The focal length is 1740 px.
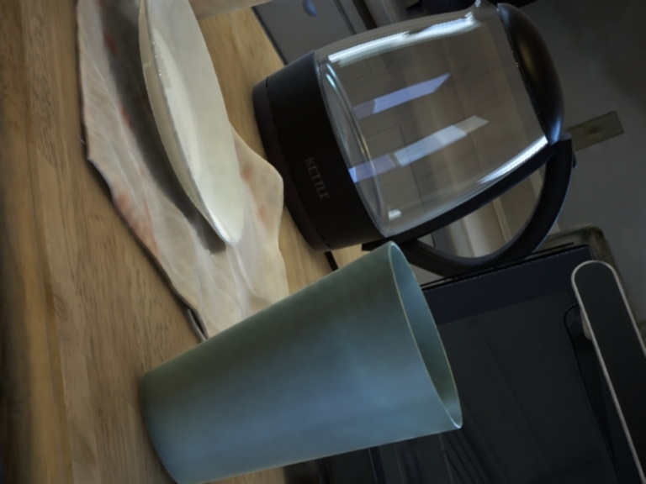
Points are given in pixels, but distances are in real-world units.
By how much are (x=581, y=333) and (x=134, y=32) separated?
308mm

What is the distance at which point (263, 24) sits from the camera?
2.790 m

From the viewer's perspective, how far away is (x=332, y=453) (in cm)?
77.1

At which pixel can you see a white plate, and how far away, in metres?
(214, 171), 1.055 metres

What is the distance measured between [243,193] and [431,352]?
359 millimetres

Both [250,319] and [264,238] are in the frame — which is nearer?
[250,319]

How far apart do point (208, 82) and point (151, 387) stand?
346 mm

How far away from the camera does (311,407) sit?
0.748m

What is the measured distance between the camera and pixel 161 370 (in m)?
0.781

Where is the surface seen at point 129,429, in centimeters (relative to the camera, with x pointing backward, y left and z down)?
(-74.6, 8.3, 8.1)

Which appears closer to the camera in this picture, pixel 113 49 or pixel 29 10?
pixel 29 10

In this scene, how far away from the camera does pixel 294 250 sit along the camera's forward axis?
126.7 centimetres

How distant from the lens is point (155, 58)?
0.924 meters

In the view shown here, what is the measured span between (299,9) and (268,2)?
5.4 cm

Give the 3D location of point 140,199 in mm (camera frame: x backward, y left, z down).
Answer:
(-875, 92, -21)

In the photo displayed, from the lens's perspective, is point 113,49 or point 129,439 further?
point 113,49

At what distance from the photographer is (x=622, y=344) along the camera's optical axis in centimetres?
93.1

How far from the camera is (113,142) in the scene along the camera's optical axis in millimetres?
864
